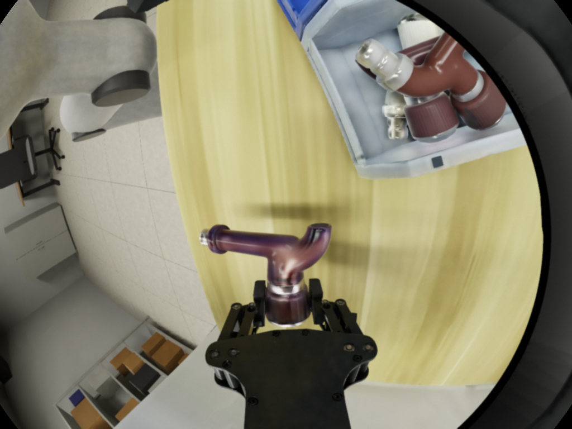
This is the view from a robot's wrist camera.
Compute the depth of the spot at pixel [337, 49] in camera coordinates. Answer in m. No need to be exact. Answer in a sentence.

In this image, the depth of the spot at pixel [337, 49] is roughly 0.17 m.

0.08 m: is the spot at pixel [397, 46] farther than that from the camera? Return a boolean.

true

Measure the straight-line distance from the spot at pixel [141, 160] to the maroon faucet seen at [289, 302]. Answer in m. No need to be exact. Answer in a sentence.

The distance from the spot at pixel [141, 160] to the maroon faucet seen at [289, 302] is 1.66 m.

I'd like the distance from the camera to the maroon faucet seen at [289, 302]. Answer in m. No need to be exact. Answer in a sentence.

The distance from the camera to the maroon faucet seen at [289, 302] comes out to 0.15 m.

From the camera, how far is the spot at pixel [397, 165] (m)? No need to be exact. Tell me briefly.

The spot at pixel [397, 165] sits 0.13 m from the camera.

